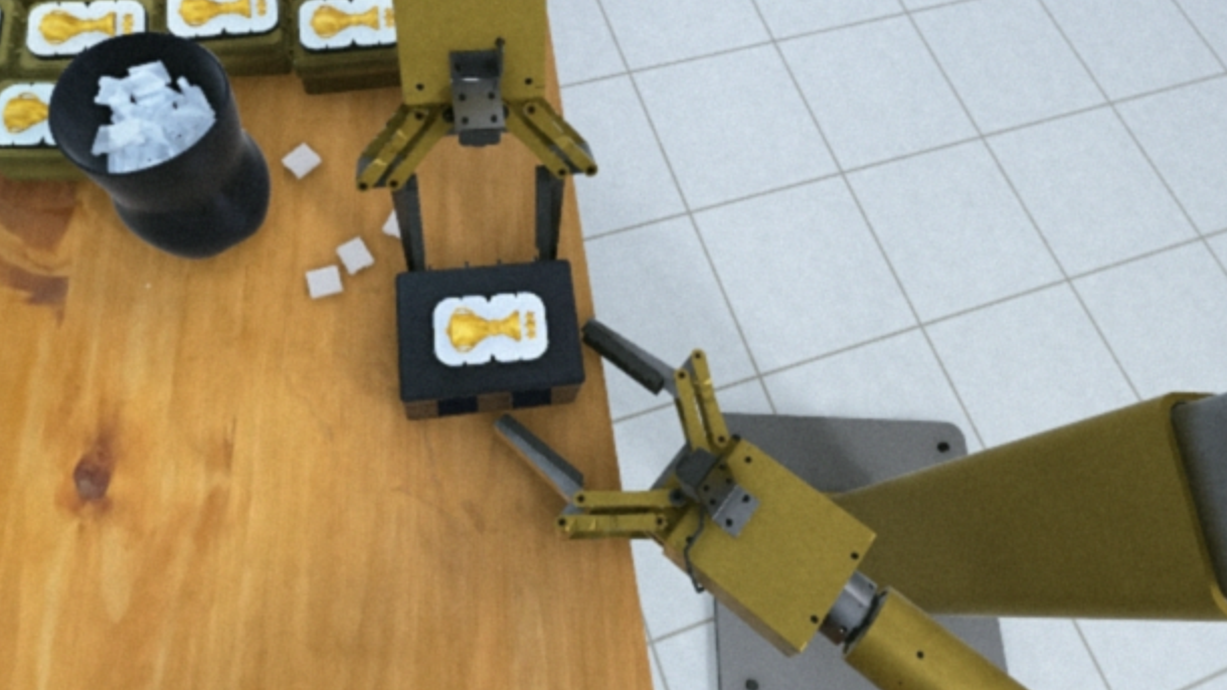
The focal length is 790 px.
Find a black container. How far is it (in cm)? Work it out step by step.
Location: (173, 194)
Edge pixels: (110, 193), (231, 87)
Apparent size = √((231 - 110)² + (193 - 87)²) = 161 px
Real size ≈ 9.5 cm
Depth = focal length × real size / apparent size = 790 × 9.5 / 161 = 46.6 cm
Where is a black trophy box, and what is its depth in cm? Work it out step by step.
Location: (461, 338)
Edge pixels: (398, 346), (579, 326)
Apparent size = √((579 - 398)² + (346 - 326)²) = 182 px
Real size ≈ 11.9 cm
Depth = focal length × real size / apparent size = 790 × 11.9 / 182 = 51.7 cm
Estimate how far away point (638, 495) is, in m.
0.49
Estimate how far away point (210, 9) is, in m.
0.60
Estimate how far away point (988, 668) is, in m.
0.42
